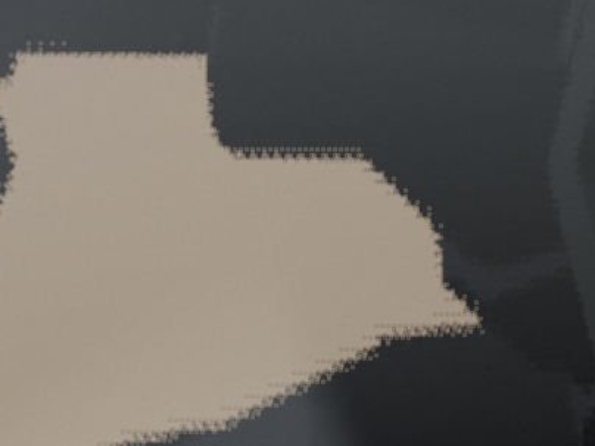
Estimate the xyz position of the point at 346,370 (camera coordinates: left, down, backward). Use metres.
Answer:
(-0.004, 0.011, -0.079)

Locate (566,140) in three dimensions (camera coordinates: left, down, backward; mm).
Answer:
(-17, -5, -65)

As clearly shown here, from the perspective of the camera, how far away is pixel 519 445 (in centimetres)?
8.5

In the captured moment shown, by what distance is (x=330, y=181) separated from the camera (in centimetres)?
6.8

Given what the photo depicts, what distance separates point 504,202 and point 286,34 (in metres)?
0.019

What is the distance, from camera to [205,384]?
81 mm

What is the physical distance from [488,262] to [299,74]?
20 millimetres

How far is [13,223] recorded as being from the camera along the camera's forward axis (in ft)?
0.233

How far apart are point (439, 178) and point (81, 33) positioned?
0.024 metres

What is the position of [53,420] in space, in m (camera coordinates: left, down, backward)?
(0.020, 0.016, -0.084)

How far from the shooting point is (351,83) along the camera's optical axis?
0.063 m

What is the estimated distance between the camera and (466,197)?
0.069 meters

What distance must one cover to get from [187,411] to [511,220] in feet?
0.101

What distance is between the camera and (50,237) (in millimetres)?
72

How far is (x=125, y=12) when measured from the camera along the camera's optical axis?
0.061 metres

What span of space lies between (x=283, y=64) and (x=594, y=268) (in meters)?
0.027

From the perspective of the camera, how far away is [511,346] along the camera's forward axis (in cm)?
7.7
